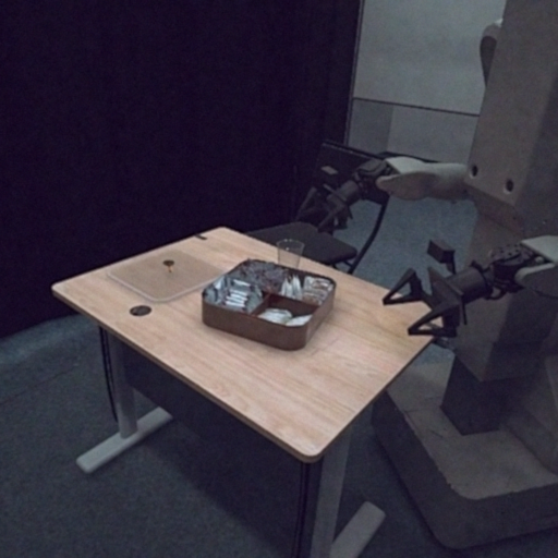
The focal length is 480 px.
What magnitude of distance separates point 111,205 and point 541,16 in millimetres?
1742

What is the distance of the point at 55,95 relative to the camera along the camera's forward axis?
1.821m

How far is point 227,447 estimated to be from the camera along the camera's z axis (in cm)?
117.6

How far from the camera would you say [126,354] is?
1357 mm

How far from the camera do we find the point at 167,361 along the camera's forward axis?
94.2 centimetres

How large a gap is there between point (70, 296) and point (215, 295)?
36.3cm

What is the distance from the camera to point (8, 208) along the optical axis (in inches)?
73.80

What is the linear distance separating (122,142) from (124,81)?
250mm

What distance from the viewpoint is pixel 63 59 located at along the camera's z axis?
1.799m

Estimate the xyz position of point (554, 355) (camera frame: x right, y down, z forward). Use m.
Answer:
(0.736, 0.205, 1.279)

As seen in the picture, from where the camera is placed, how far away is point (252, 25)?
245.0 centimetres

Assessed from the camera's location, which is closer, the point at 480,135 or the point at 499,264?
the point at 499,264

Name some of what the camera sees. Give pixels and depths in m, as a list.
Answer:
- clear box lid (176, 266): 1.301 m
- brown tea box (239, 328): 1.019 m
- clear cup (292, 253): 1.242 m

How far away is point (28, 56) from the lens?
1.696 m

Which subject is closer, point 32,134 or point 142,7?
point 32,134

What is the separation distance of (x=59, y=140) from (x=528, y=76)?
1670 millimetres

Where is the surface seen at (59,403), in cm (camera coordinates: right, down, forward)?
(-77.3, 43.9, 168.3)

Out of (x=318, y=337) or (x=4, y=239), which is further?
(x=4, y=239)
